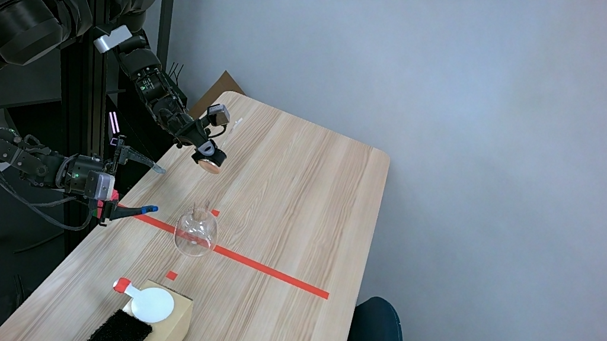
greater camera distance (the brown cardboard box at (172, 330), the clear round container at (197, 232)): The clear round container.
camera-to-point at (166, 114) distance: 3.6 feet.
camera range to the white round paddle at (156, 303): 2.8 feet.
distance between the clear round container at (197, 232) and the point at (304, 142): 2.0 feet.
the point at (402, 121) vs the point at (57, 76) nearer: The point at (402, 121).
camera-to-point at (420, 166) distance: 5.1 feet.
